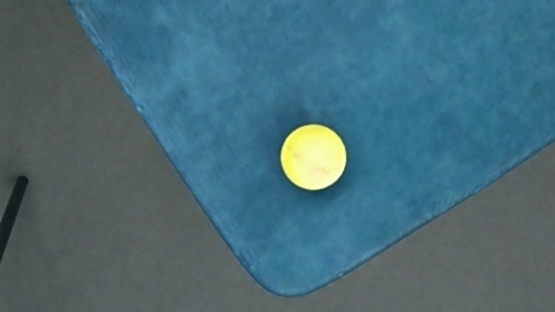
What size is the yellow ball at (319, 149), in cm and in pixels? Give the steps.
Physical size ≈ 6.3 cm
Opposite edges: (290, 180), (336, 133)
Apparent size = √((336 − 290)² + (180 − 133)²) = 66 px
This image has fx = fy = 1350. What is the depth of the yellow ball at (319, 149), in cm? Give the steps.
Depth = focal length × physical size / apparent size = 1350 × 6.3 / 66 = 128.9 cm
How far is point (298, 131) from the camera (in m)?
1.296
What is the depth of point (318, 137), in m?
1.283
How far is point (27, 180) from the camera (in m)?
2.033
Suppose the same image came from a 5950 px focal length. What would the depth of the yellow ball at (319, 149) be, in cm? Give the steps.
Depth = focal length × physical size / apparent size = 5950 × 6.3 / 66 = 568.0 cm
